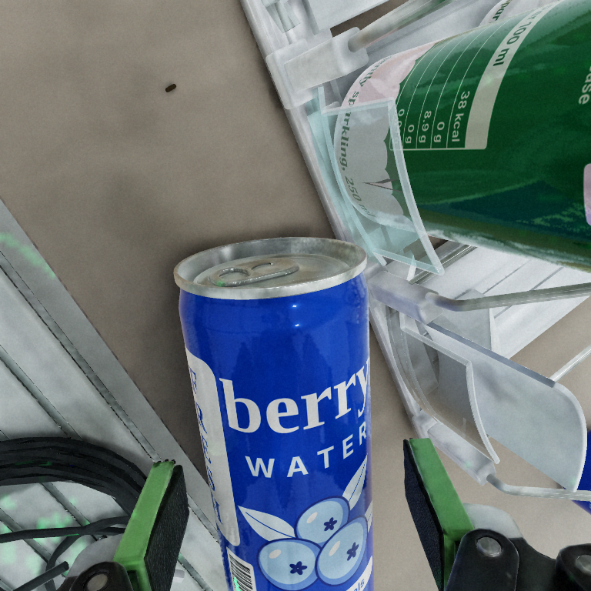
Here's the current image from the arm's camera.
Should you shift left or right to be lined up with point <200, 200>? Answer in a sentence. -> Aligning the TCP with point <200, 200> requires a shift to the left.
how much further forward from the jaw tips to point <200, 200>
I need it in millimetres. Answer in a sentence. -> The remaining forward travel before the fingers are even with point <200, 200> is 10 mm.
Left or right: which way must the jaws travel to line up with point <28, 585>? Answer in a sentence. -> From the hand's current position, point <28, 585> is to the left.
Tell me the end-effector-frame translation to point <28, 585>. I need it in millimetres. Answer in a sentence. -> The gripper should go 133 mm to the left, 108 mm down and 46 mm forward.
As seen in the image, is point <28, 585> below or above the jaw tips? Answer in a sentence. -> In the image, point <28, 585> is below the jaw tips.
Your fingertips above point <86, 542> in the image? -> Yes.
